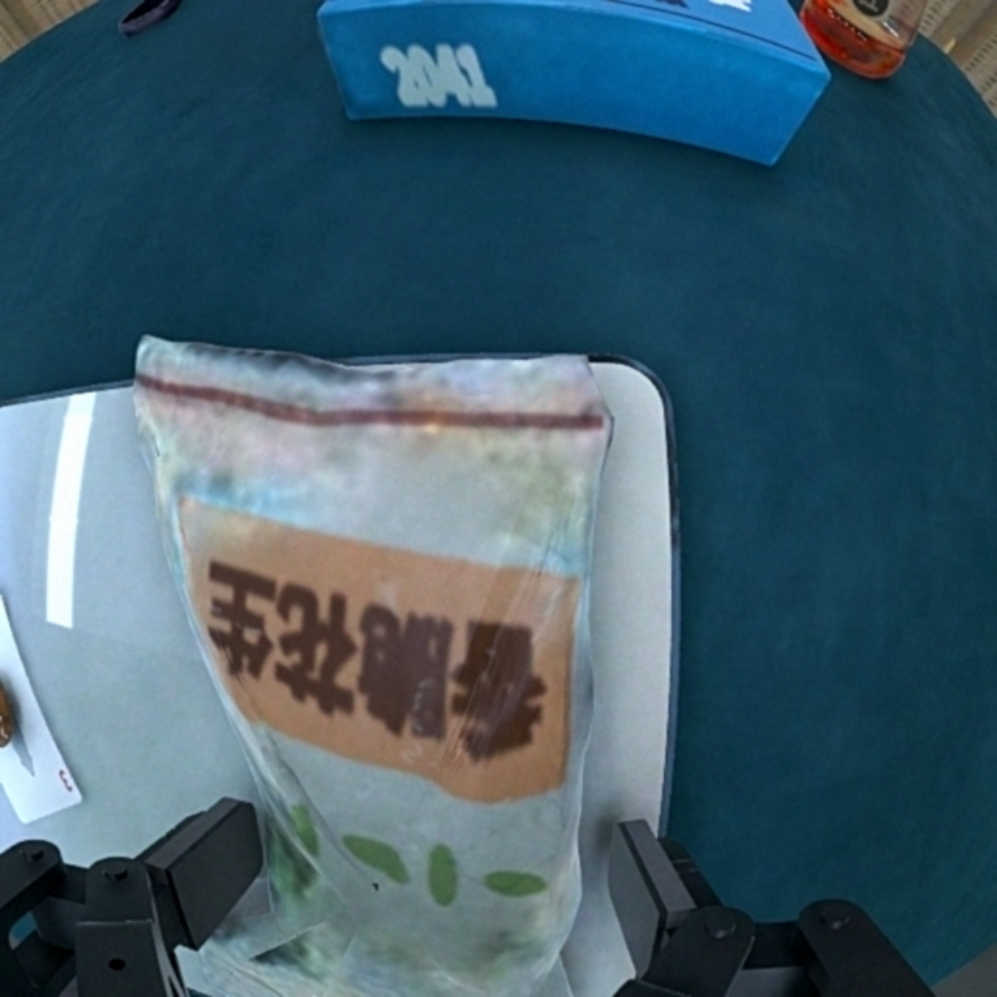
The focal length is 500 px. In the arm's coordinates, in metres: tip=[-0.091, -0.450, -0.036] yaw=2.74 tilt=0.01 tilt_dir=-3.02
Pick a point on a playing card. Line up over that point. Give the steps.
Playing card: at (47, 796)
Where the gripper would land: (433, 826)
Offset right in the picture ≈ -0.148 m
Offset up in the picture ≈ -0.025 m, ignoring height (the point only appears above the landing spot because of the viewpoint)
Picture right, in the arm's axes = (cos(yaw), sin(yaw)) = (cos(2.74), sin(2.74)) = (-0.920, 0.391)
Picture up, in the arm's axes = (-sin(yaw), cos(yaw)) = (-0.391, -0.920)
Move = offset right × picture right + offset up × picture up = -0.148 × (-0.920, 0.391) + (-0.025) × (-0.391, -0.920) = (0.146, -0.035) m
New position = tip + move = (-0.091, -0.450) + (0.146, -0.035) = (0.055, -0.485) m
Distance to move = √(0.146² + (-0.035)²) = 0.150 m
Already lined up (within 0.02 m)? 0.150 ≥ 0.02, so no
